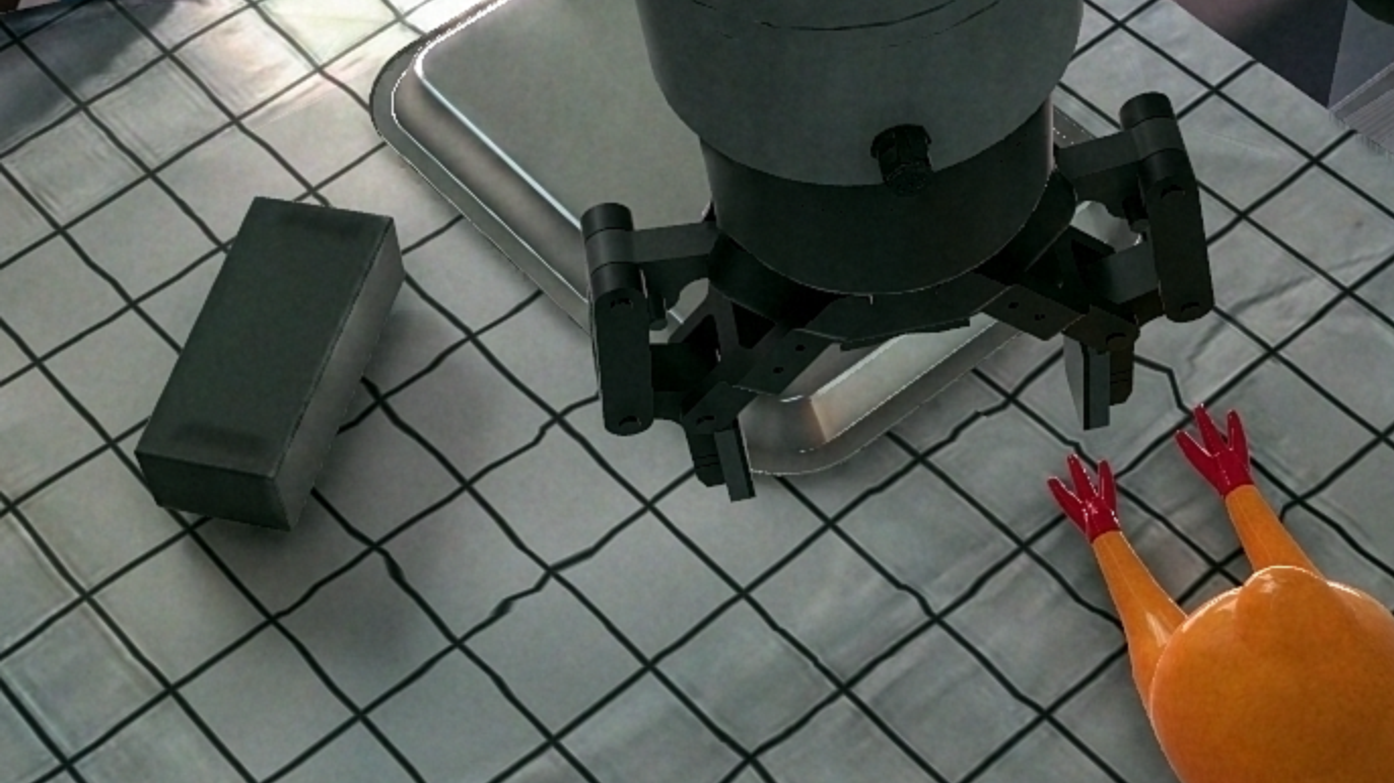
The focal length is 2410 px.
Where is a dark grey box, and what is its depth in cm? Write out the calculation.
Position in the image: (281, 299)
Endpoints: (202, 514), (338, 209)
Span in the image = sqrt((338 - 202)^2 + (514 - 209)^2) = 334 px
Actual span: about 11.5 cm
Distance from the camera = focal length * actual span / span in the image = 2410 * 11.5 / 334 = 83.0 cm
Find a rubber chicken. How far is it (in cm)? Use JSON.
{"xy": [1297, 729], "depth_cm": 65.4}
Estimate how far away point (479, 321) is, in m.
0.83
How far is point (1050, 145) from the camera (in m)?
0.51
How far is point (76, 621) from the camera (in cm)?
76.4
